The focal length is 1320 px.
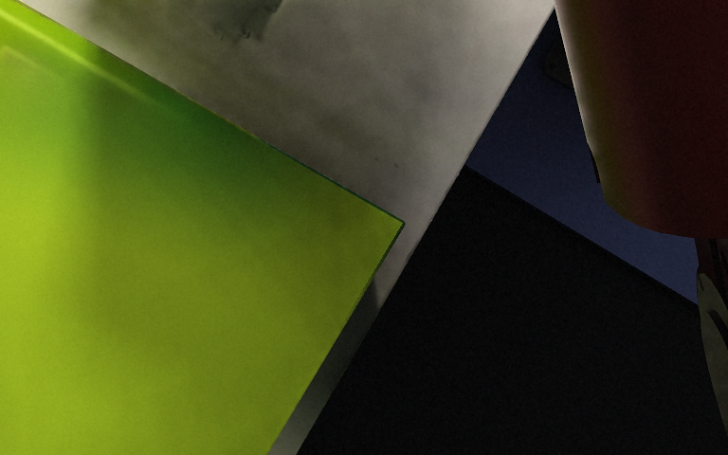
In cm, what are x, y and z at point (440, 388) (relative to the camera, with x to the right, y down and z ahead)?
(7.1, 15.0, 124.0)

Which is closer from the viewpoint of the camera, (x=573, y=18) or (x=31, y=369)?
(x=573, y=18)

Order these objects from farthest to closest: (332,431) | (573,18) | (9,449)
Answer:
(332,431) → (9,449) → (573,18)

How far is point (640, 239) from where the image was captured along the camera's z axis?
1232mm

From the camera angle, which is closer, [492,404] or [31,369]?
[31,369]

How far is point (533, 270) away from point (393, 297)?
0.443 ft

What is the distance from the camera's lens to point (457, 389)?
4.074 feet

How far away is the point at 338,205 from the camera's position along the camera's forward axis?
1.275ft

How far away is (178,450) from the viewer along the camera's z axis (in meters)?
0.382

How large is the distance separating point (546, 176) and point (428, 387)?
225 mm

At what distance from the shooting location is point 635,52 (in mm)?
241

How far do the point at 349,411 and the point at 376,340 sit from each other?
0.071 metres

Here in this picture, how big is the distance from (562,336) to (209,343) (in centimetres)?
90.2

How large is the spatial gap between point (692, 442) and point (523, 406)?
0.167 meters

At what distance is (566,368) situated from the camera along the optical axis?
49.29 inches

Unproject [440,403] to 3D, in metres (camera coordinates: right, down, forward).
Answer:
(0.071, 0.165, 1.240)

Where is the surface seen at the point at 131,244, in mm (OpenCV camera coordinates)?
(-67, 5, 383)

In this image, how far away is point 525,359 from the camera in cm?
124.9

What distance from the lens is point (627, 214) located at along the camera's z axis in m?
0.270

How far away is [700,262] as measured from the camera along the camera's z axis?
1.039 feet

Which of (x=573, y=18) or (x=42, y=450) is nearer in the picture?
(x=573, y=18)

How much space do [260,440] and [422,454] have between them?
870 millimetres

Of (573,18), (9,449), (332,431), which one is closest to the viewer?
(573,18)
